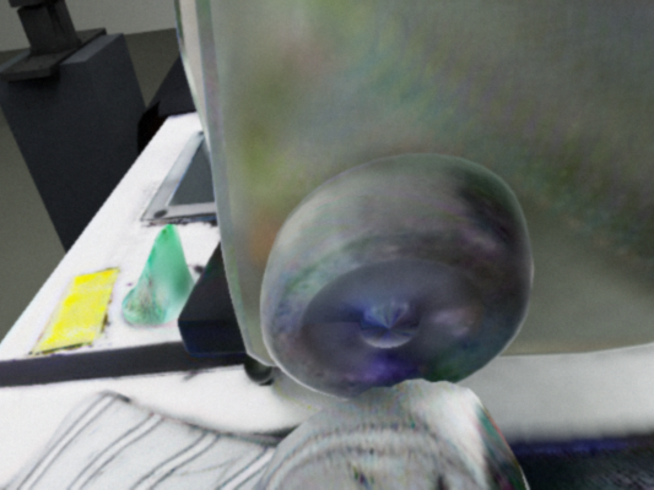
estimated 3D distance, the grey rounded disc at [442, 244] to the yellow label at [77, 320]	21 cm.
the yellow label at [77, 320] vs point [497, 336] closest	Point [497, 336].
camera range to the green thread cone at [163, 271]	26 cm.
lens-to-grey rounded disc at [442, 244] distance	14 cm.
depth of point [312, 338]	16 cm.
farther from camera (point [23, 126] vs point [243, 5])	Point [23, 126].
